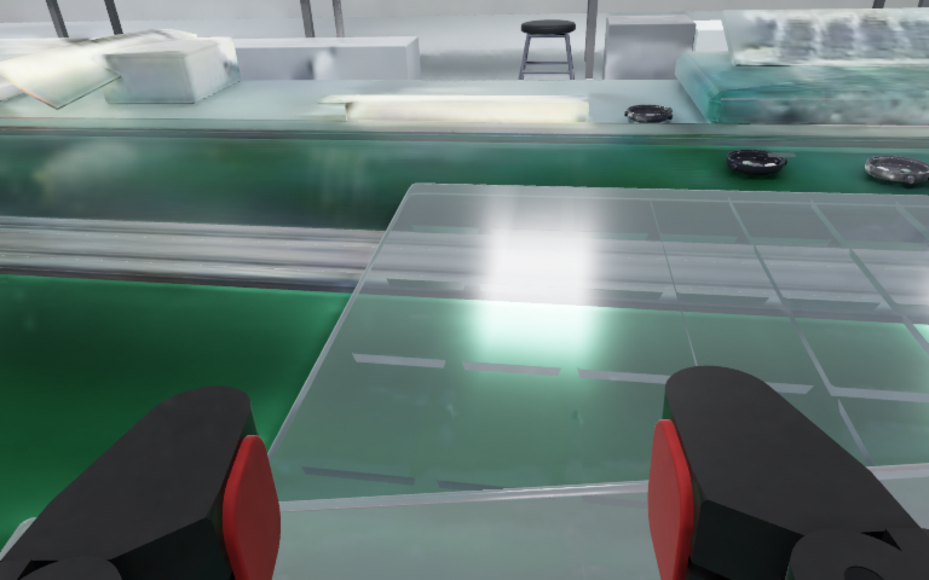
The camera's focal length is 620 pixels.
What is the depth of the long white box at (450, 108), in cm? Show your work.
Actual size ≈ 26.0 cm
Opposite edges: (345, 108), (589, 108)
Size in the image = 589 - 345 = 244 px
Depth = focal length · actual size / size in the image = 620 · 26.0 / 244 = 66.1 cm
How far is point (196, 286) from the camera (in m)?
0.38
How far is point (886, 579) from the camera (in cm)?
9.7
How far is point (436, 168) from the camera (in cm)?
55.7
